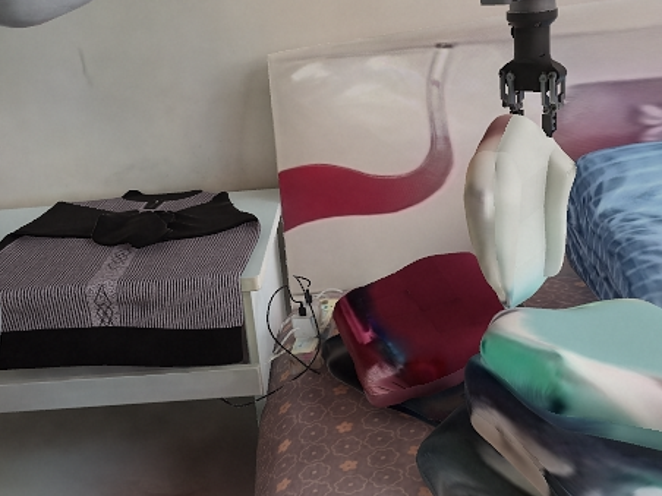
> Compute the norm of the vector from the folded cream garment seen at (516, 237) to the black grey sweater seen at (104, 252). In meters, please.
approx. 0.74 m
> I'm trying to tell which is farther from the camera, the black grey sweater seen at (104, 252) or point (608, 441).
the black grey sweater seen at (104, 252)
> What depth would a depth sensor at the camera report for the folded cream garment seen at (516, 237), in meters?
approx. 1.14 m
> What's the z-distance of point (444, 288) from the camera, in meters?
approx. 1.39 m
